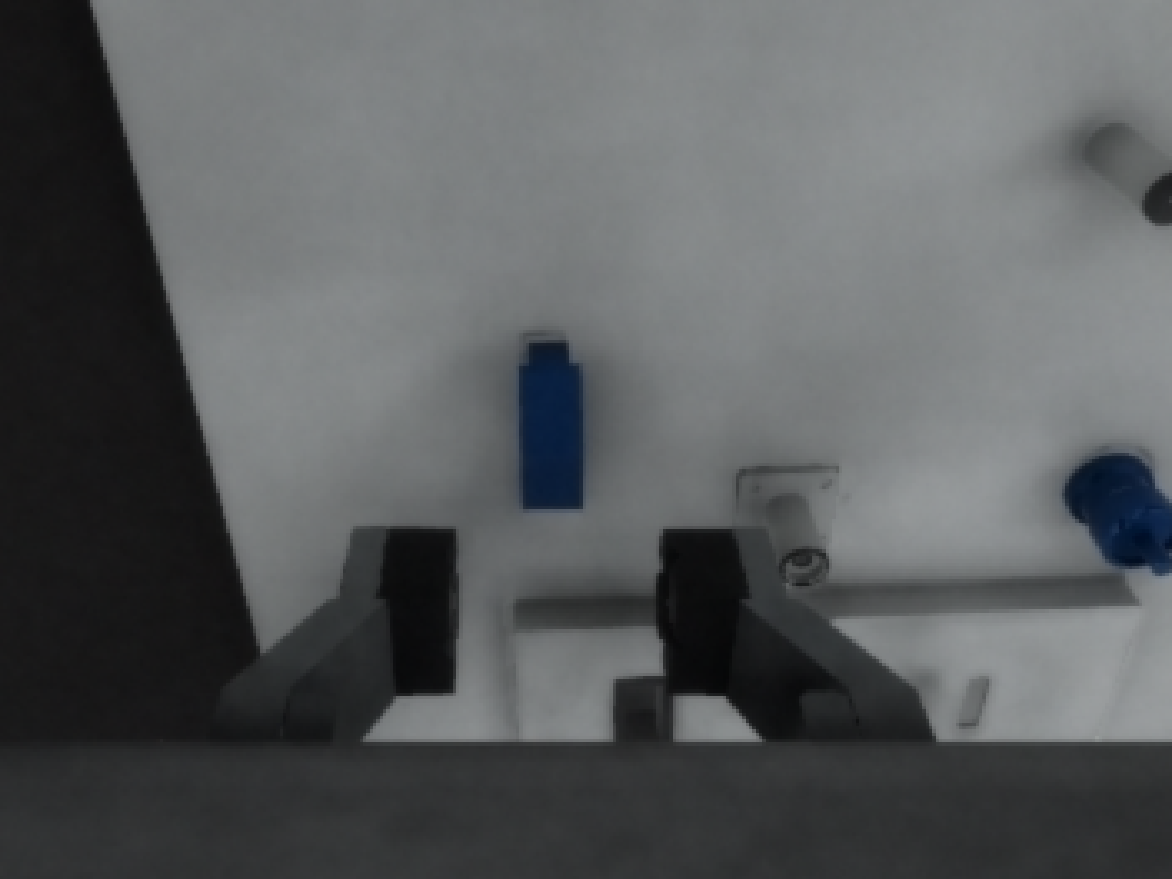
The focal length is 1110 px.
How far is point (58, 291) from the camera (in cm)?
18.3
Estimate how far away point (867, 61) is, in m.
0.155
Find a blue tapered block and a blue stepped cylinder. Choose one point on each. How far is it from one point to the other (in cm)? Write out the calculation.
Blue tapered block: pixel (551, 374), depth ≈ 16.9 cm
Blue stepped cylinder: pixel (1107, 484), depth ≈ 19.0 cm
Difference across the image ≈ 9.7 cm
Depth difference = 19.0 - 16.9 = 2.1 cm
Straight-line distance = sqrt(difference across the image^2 + depth difference^2) = sqrt(9.7^2 + 2.1^2) = 9.9 cm
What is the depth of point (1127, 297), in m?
0.176
